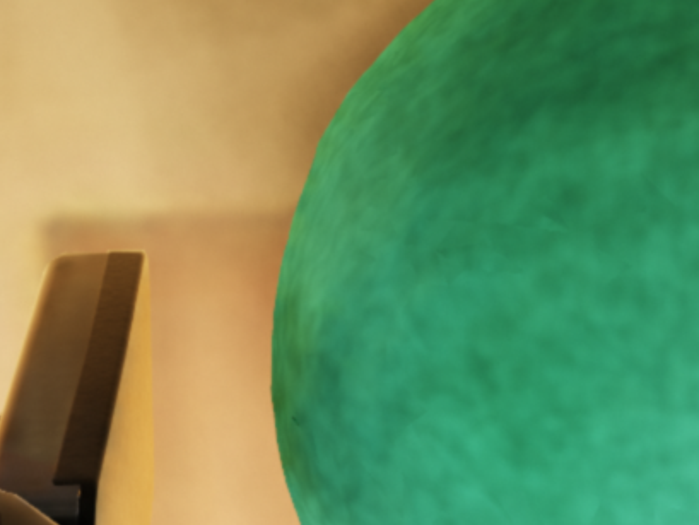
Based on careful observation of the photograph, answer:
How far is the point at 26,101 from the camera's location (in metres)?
0.189

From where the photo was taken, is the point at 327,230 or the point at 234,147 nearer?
the point at 327,230

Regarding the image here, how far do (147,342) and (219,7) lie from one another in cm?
4.4

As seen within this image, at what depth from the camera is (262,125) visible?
0.191 meters

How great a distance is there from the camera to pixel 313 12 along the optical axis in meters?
0.187

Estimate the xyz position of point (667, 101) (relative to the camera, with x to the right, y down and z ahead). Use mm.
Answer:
(21, -11, 138)

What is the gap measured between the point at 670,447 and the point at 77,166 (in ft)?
0.254

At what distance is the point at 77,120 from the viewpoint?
19.0cm

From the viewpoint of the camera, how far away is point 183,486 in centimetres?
20.7

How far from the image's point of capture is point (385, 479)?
142 millimetres

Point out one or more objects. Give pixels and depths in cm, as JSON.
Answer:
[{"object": "green ball", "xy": [663, 452], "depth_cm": 13.4}]

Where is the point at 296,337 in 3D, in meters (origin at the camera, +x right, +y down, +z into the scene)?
(-0.004, 0.005, 0.151)

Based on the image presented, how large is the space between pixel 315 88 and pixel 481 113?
49mm

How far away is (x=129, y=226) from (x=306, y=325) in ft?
0.165

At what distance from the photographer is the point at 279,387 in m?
0.155

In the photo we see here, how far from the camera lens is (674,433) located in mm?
133

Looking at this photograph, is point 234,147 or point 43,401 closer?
point 43,401
